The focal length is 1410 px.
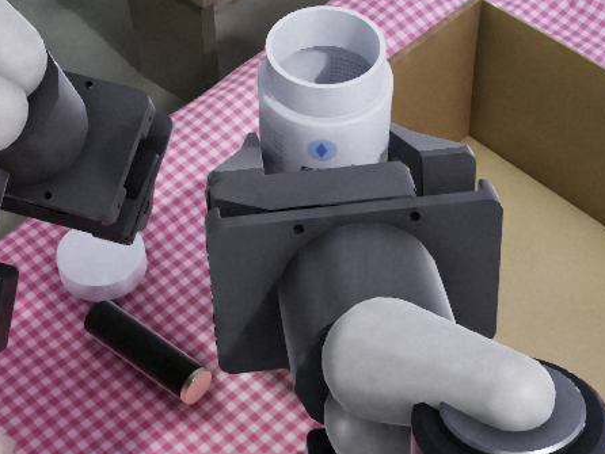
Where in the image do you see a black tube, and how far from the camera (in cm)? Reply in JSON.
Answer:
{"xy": [190, 372], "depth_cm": 72.2}

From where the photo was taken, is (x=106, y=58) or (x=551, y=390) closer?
(x=551, y=390)

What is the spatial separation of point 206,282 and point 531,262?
0.182 metres

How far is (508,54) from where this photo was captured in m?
0.787

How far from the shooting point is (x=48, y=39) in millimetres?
1556

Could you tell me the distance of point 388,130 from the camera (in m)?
0.538

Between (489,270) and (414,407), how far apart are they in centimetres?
10.0

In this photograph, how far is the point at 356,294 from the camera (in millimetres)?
447

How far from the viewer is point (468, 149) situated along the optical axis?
1.656 feet

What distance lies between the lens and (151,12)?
56.19 inches

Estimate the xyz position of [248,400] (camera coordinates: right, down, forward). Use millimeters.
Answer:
(-28, 91, 735)

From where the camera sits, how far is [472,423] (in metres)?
0.395

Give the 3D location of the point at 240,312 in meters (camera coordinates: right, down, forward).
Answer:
(-0.022, 0.030, 0.493)

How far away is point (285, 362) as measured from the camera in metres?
0.509

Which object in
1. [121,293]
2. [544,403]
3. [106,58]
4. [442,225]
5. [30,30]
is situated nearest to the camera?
[544,403]

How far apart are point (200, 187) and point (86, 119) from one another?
7.22 inches

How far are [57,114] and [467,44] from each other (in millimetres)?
271

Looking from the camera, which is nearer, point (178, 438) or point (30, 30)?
point (30, 30)
